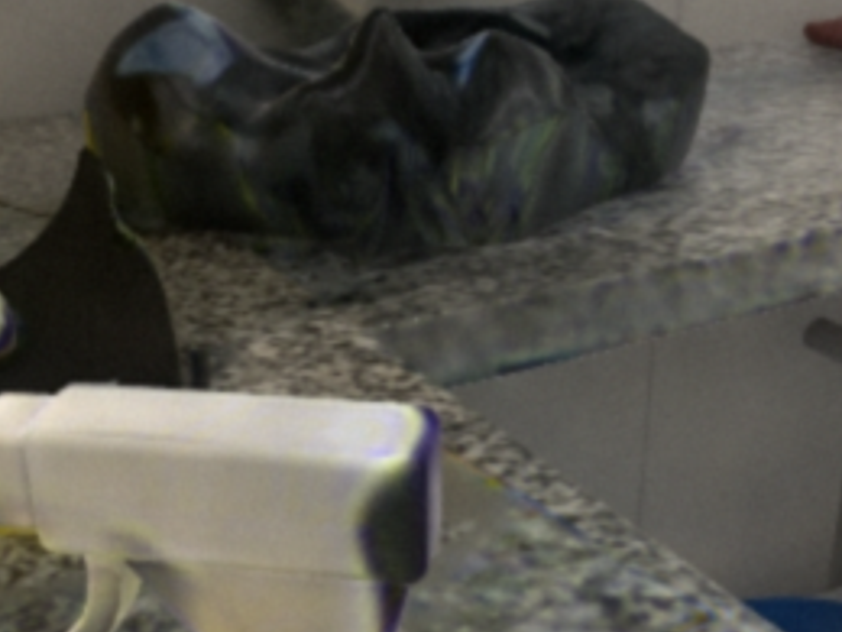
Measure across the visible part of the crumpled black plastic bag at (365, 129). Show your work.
Actual size ≈ 37.6 cm
Opposite edges: (87, 138), (699, 119)
Size in pixels = √((699 - 87)² + (138 - 119)²) = 612 px
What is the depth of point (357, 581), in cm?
17.2
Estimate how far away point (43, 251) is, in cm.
59.7
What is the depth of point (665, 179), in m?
0.832
